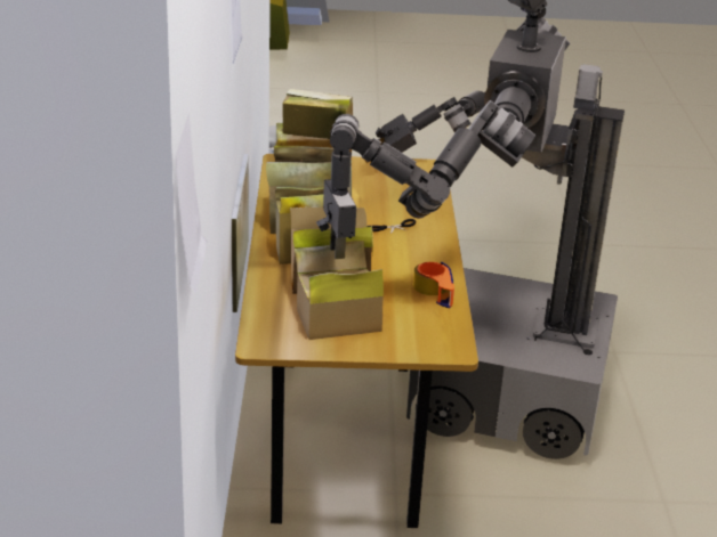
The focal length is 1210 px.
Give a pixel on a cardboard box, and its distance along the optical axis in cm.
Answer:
[301,111], 369.7 cm

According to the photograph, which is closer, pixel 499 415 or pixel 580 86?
pixel 580 86

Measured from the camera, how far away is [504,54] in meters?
3.37

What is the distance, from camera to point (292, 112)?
145.84 inches

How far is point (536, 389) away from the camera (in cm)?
363.0

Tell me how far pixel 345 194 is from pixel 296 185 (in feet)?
1.62

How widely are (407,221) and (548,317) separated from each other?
21.51 inches

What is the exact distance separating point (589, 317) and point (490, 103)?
3.017 ft

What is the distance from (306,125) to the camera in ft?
12.19

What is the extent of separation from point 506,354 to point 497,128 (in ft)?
2.79

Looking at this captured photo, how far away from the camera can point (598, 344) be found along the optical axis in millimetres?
3747

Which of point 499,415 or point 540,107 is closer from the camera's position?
point 540,107

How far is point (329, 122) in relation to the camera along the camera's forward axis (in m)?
3.70

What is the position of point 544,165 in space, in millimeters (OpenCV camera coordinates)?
(536, -297, 3507)

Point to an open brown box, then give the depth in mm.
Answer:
(332, 289), 2987 mm

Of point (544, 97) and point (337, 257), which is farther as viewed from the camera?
point (544, 97)

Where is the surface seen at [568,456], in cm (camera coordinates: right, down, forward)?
(64.2, 57.7, 371.8)

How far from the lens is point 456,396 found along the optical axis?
372.8 cm

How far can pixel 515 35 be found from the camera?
3509mm
